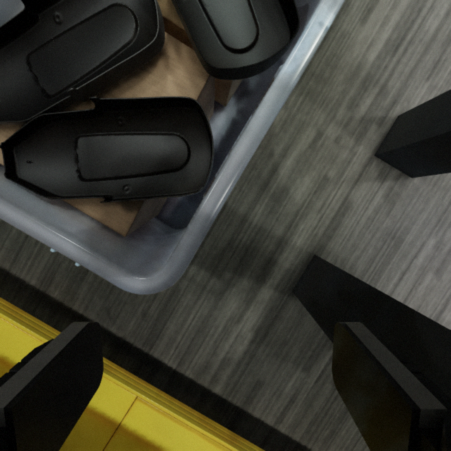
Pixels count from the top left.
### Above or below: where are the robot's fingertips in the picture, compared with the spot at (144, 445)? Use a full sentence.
In the picture, the robot's fingertips are above the spot at (144, 445).

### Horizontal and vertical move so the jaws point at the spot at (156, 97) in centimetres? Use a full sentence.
Relative to where the gripper currently aims, the spot at (156, 97) lies 9.3 centimetres left and 17.1 centimetres up.

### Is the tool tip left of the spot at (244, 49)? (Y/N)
Y

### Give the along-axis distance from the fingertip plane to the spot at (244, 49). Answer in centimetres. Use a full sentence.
The approach depth from the fingertips to the spot at (244, 49) is about 34.8 centimetres.

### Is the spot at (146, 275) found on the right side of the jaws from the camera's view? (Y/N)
N

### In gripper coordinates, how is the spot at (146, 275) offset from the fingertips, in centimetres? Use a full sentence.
Measured from the fingertips in gripper coordinates, the spot at (146, 275) lies 10.4 centimetres left, 6.9 centimetres down and 27.8 centimetres forward.

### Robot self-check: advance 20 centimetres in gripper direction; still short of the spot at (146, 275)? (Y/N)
Y

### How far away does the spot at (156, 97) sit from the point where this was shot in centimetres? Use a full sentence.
The camera's distance to the spot at (156, 97) comes out to 39.0 centimetres.

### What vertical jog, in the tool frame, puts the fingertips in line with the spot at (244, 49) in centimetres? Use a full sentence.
The up/down offset of the spot at (244, 49) from the tool axis, in the end effector's frame, is 24.3 centimetres up.

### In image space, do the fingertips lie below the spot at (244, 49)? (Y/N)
Y.

